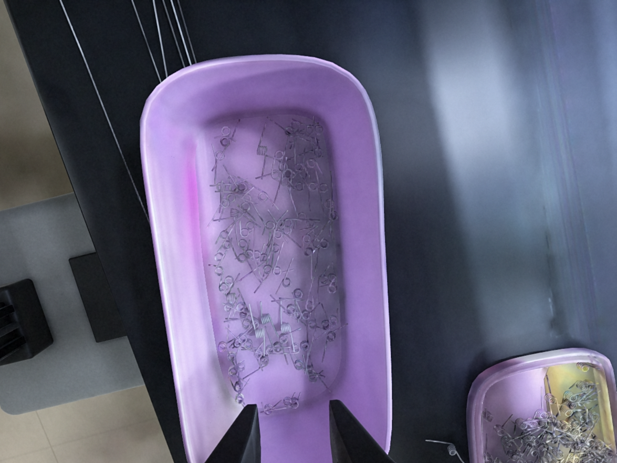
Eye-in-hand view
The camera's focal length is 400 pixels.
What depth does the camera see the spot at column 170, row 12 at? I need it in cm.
16.0
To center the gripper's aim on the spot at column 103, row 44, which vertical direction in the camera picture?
up
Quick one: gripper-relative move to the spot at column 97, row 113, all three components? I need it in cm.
8.0 left; 7.8 up; 9.1 forward
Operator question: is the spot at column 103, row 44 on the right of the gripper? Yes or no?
No
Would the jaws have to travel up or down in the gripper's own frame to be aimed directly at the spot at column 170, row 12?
up
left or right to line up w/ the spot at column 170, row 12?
left
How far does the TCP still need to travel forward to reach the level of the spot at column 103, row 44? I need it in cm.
9.6
